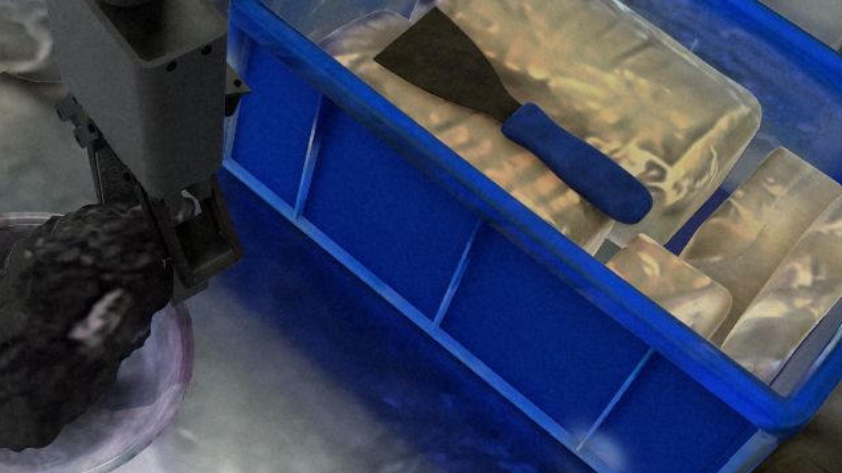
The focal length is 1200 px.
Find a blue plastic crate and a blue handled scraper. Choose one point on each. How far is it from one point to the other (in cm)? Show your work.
Blue plastic crate: at (343, 147), depth ≈ 74.9 cm
Blue handled scraper: at (426, 58), depth ≈ 78.9 cm
Gap across the image ≈ 8.4 cm
Depth gap = 78.9 − 74.9 = 4.0 cm
Straight-line distance = √(gap across the image² + depth gap²) = √(8.4² + 4.0²) = 9.3 cm
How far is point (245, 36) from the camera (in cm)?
74.5
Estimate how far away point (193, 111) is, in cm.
51.9
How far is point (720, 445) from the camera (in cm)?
66.7
